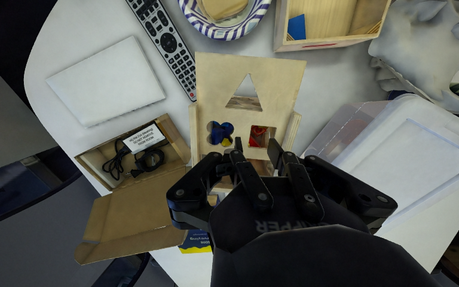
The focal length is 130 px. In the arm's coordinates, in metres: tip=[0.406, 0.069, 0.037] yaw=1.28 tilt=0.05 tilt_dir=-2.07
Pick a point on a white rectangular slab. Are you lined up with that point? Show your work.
White rectangular slab: at (92, 94)
Going straight down, the gripper lands at: (247, 120)
Error right in the image ≈ -0.344 m
Error up in the image ≈ 0.032 m
Image right, in the arm's axes = (cos(yaw), sin(yaw)) = (cos(1.28), sin(1.28)) = (0.287, 0.958)
Image up, in the arm's axes = (-sin(yaw), cos(yaw)) = (-0.958, 0.287)
Move = error right × image right + error up × image up = -0.344 × (0.287, 0.958) + 0.032 × (-0.958, 0.287) = (-0.129, -0.320) m
Goal = tip + move = (0.406, 0.069) + (-0.129, -0.320) = (0.277, -0.251) m
Length of the move = √((-0.129)² + (-0.320)²) = 0.345 m
Lined up (within 0.02 m)? 0.345 ≥ 0.02, so no
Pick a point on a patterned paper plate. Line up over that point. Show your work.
Patterned paper plate: at (199, 12)
Going straight down, the gripper lands at: (247, 120)
Error right in the image ≈ -0.094 m
Error up in the image ≈ 0.170 m
Image right, in the arm's axes = (cos(yaw), sin(yaw)) = (cos(1.28), sin(1.28)) = (0.287, 0.958)
Image up, in the arm's axes = (-sin(yaw), cos(yaw)) = (-0.958, 0.287)
Move = error right × image right + error up × image up = -0.094 × (0.287, 0.958) + 0.170 × (-0.958, 0.287) = (-0.190, -0.041) m
Goal = tip + move = (0.406, 0.069) + (-0.190, -0.041) = (0.216, 0.028) m
Length of the move = √((-0.190)² + (-0.041)²) = 0.194 m
Lined up already (within 0.02 m)? 0.194 ≥ 0.02, so no
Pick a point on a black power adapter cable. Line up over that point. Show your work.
Black power adapter cable: at (138, 162)
Going straight down, the gripper lands at: (247, 120)
Error right in the image ≈ -0.270 m
Error up in the image ≈ -0.130 m
Image right, in the arm's axes = (cos(yaw), sin(yaw)) = (cos(1.28), sin(1.28)) = (0.287, 0.958)
Image up, in the arm's axes = (-sin(yaw), cos(yaw)) = (-0.958, 0.287)
Move = error right × image right + error up × image up = -0.270 × (0.287, 0.958) + (-0.130) × (-0.958, 0.287) = (0.047, -0.296) m
Goal = tip + move = (0.406, 0.069) + (0.047, -0.296) = (0.453, -0.227) m
Length of the move = √(0.047² + (-0.296)²) = 0.300 m
Lined up already (within 0.02 m)? 0.300 ≥ 0.02, so no
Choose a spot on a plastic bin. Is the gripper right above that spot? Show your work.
Plastic bin: at (348, 126)
Going straight down, the gripper lands at: (247, 120)
Error right in the image ≈ 0.179 m
Error up in the image ≈ 0.003 m
Image right, in the arm's axes = (cos(yaw), sin(yaw)) = (cos(1.28), sin(1.28)) = (0.287, 0.958)
Image up, in the arm's axes = (-sin(yaw), cos(yaw)) = (-0.958, 0.287)
Move = error right × image right + error up × image up = 0.179 × (0.287, 0.958) + 0.003 × (-0.958, 0.287) = (0.048, 0.172) m
Goal = tip + move = (0.406, 0.069) + (0.048, 0.172) = (0.454, 0.241) m
Length of the move = √(0.048² + 0.172²) = 0.179 m
Lined up (within 0.02 m)? 0.179 ≥ 0.02, so no
